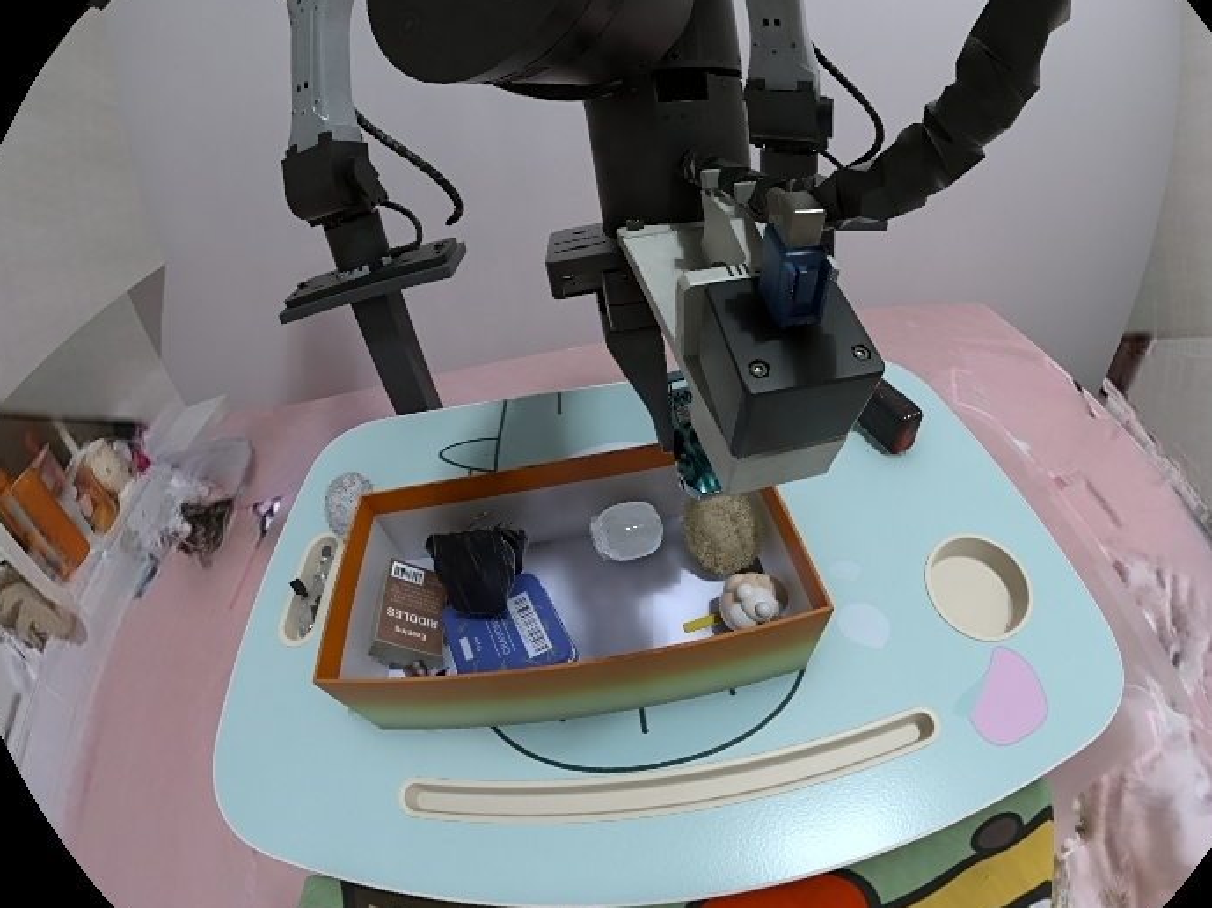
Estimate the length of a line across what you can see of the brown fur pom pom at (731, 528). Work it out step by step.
True size ≈ 4.4 cm
Edges: (686, 542), (759, 520)
Size in pixels = sqrt((759 - 686)^2 + (542 - 520)^2) = 76 px
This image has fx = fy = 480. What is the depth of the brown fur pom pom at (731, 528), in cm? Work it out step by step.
Depth = focal length * true size / size in pixels = 480 * 4.4 / 76 = 27.8 cm
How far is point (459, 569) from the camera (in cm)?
21.9
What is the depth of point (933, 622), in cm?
23.6
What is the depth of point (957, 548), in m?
0.282
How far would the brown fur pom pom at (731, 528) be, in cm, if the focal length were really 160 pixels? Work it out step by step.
Depth = focal length * true size / size in pixels = 160 * 4.4 / 76 = 9.3 cm
